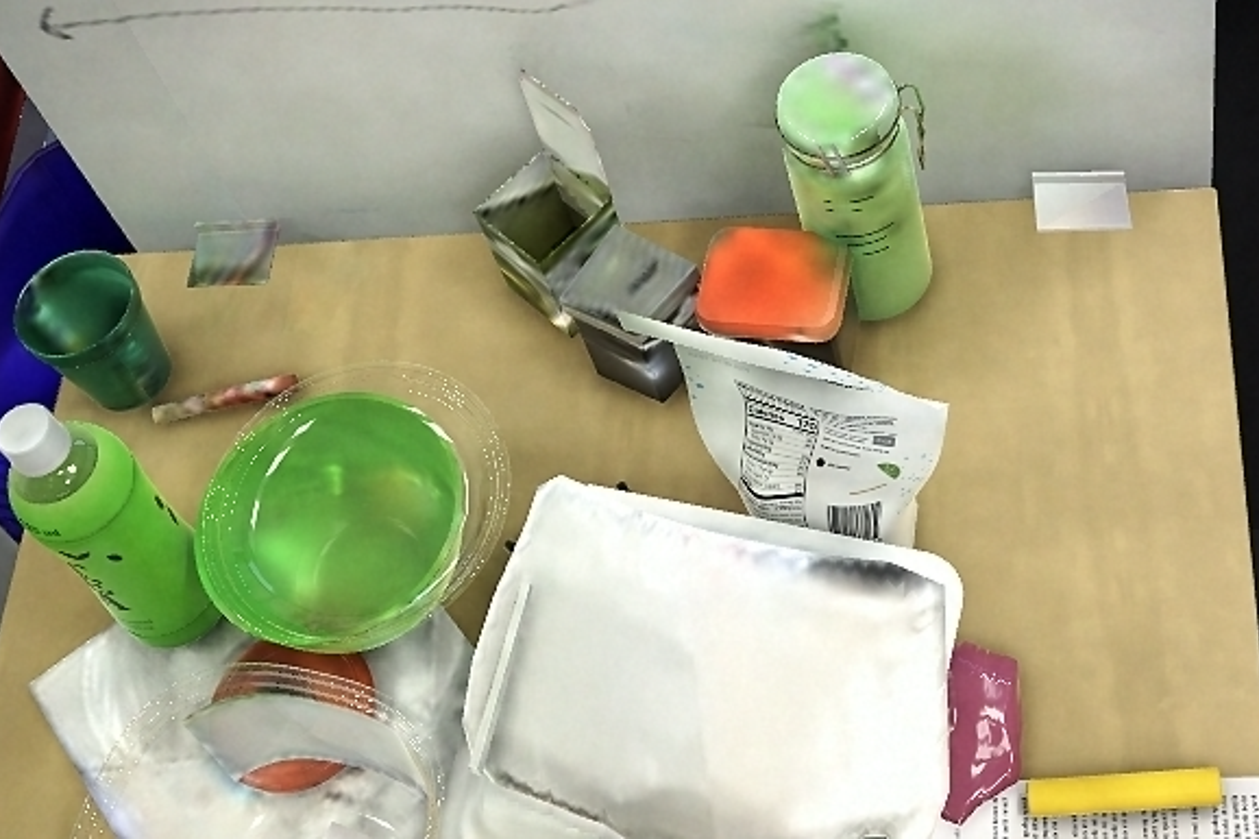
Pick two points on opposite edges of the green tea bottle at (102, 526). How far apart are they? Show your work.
Real size ≈ 6.3 cm
Edge pixels: (65, 564), (150, 479)
Apparent size = √((150 - 65)² + (564 - 479)²) = 120 px
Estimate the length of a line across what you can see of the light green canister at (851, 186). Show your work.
Real size ≈ 7.1 cm
Edge pixels: (793, 189), (916, 183)
Apparent size = √((916 - 793)² + (189 - 183)²) = 123 px
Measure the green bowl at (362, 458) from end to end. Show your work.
Real size ≈ 17.3 cm
Edge pixels: (242, 620), (470, 392)
Apparent size = √((470 - 242)² + (620 - 392)²) = 322 px
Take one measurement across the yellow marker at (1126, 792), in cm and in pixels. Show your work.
Real size ≈ 9.6 cm
Edge pixels: (1028, 799), (1221, 786)
Apparent size = √((1221 - 1028)² + (799 - 786)²) = 193 px
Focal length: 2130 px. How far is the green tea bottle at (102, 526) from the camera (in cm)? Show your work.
Distance = focal length × real size / apparent size = 2130 × 6.3 / 120 = 111.8 cm
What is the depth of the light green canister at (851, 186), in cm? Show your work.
Distance = focal length × real size / apparent size = 2130 × 7.1 / 123 = 123.0 cm
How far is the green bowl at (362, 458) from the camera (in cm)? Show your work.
Distance = focal length × real size / apparent size = 2130 × 17.3 / 322 = 114.4 cm
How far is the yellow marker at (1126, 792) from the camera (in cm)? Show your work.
Distance = focal length × real size / apparent size = 2130 × 9.6 / 193 = 105.9 cm
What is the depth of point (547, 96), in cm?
122.1
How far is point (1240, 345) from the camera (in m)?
2.07
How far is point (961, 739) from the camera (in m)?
1.11
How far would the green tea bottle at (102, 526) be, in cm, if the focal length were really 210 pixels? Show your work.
Distance = focal length × real size / apparent size = 210 × 6.3 / 120 = 11.0 cm
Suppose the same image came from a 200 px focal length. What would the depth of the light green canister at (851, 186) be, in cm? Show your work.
Distance = focal length × real size / apparent size = 200 × 7.1 / 123 = 11.5 cm
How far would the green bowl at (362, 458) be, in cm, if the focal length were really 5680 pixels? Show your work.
Distance = focal length × real size / apparent size = 5680 × 17.3 / 322 = 305.2 cm
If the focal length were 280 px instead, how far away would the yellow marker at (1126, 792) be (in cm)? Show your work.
Distance = focal length × real size / apparent size = 280 × 9.6 / 193 = 13.9 cm
